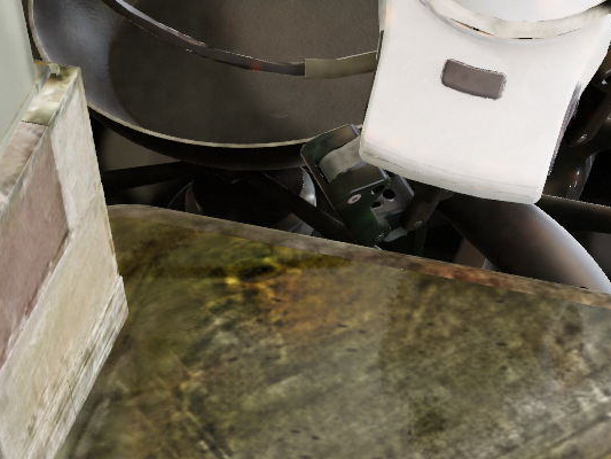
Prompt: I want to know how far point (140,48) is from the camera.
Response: 1.26 m, roughly.

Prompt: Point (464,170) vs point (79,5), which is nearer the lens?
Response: That's point (464,170).

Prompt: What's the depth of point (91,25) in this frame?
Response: It's roughly 1.26 m from the lens.

